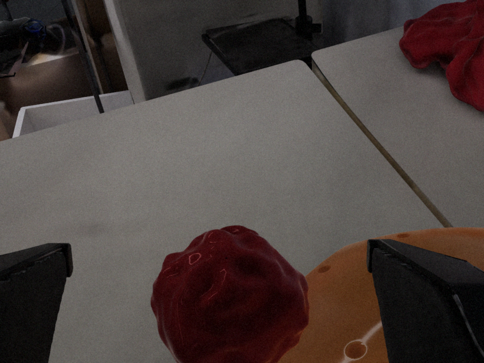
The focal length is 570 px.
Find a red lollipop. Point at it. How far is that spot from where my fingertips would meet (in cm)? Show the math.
Where the fingertips would meet: at (220, 254), depth ~ 9.2 cm
Red lollipop: at (234, 298), depth ~ 9.2 cm
Ahead = object depth - fingertip depth = 9.2 - 9.2 = 0.0 cm
Right of the fingertips ~ 0.2 cm
Down from the fingertips ~ 0.7 cm
Total distance = sqrt(ahead**2 + right**2 + down**2) = sqrt(0.0**2 + 0.2**2 + 0.7**2) = 0.7 cm
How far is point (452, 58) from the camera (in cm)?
58.5
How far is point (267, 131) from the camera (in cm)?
57.4
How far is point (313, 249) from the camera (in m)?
0.45
